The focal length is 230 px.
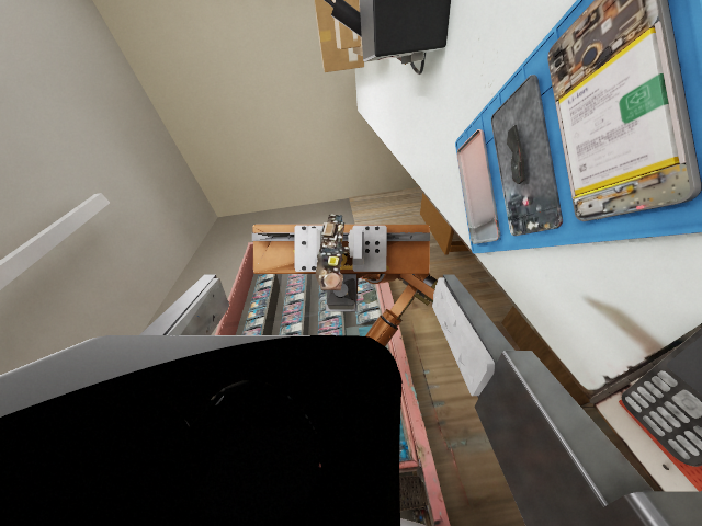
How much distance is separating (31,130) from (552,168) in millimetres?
2004

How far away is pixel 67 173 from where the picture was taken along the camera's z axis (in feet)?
4.060

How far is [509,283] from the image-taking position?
0.332 m

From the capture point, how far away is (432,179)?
0.541 metres

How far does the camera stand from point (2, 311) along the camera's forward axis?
938 millimetres

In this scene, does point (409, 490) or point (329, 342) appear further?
point (409, 490)

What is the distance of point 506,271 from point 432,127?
0.347 m

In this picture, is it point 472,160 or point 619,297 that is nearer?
point 619,297

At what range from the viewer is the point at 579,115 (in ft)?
0.645

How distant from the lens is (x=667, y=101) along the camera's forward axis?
0.483ft

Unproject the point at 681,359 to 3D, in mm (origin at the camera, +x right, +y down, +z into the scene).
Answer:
(217, 64, 154)

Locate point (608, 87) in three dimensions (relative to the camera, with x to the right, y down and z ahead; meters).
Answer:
(0.191, -0.131, 0.174)

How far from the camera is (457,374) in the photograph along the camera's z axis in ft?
3.689

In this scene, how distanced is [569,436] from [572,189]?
257 millimetres

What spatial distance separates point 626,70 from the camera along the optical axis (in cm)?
16.2

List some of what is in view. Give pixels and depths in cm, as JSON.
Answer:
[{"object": "open smartphone", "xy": [632, 138], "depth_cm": 16.5}, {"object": "small circuit board", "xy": [335, 224], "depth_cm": 13.2}, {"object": "blue work mat", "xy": [601, 228], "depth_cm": 20.0}, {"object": "pink phone back cover", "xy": [474, 166], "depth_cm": 36.3}]

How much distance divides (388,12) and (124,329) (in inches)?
76.50

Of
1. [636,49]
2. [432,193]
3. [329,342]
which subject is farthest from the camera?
[432,193]
